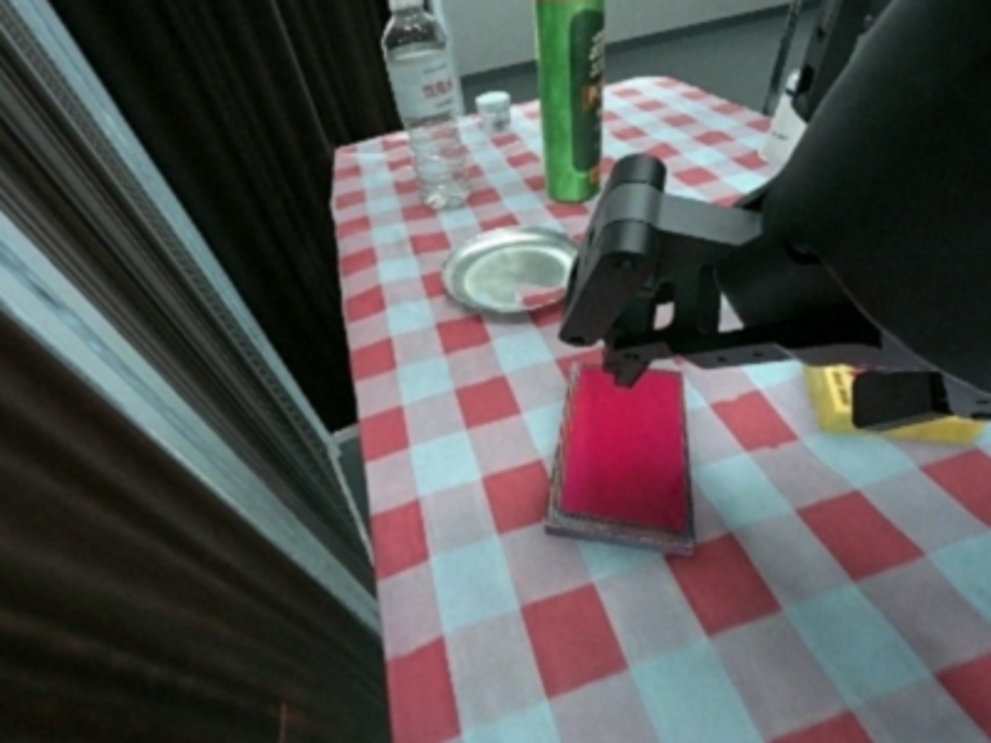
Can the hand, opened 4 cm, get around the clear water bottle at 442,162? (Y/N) N.
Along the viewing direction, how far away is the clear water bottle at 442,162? Roughly 51.1 cm.
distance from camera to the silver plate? Roughly 46.8 cm.
